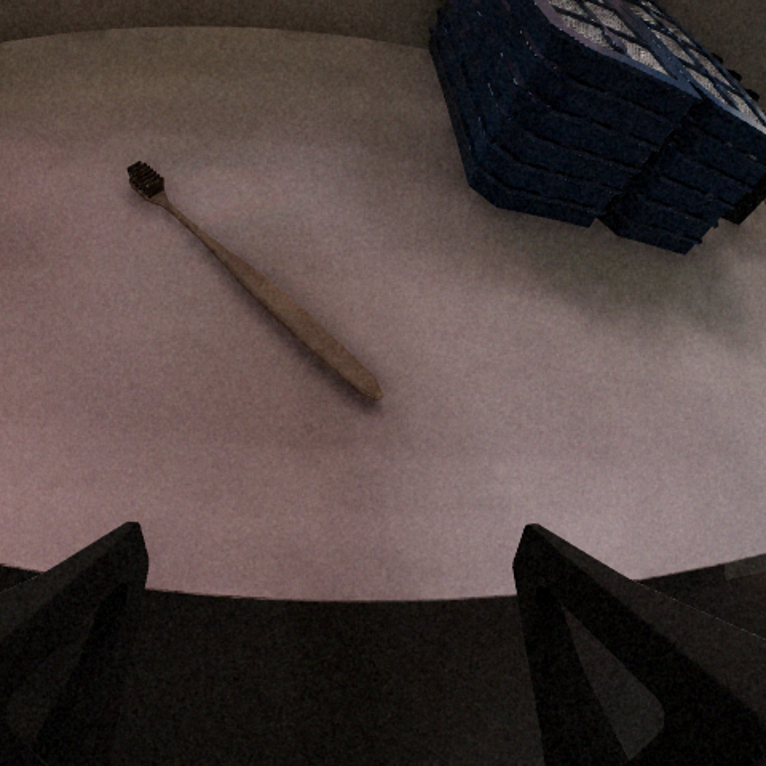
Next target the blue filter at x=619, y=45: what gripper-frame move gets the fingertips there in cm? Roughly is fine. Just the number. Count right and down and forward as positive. +14, -15, +15
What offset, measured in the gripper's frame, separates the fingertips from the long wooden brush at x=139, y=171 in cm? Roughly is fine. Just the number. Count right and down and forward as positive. -10, -8, +17
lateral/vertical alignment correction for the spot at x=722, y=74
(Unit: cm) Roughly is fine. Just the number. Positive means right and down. +26, -17
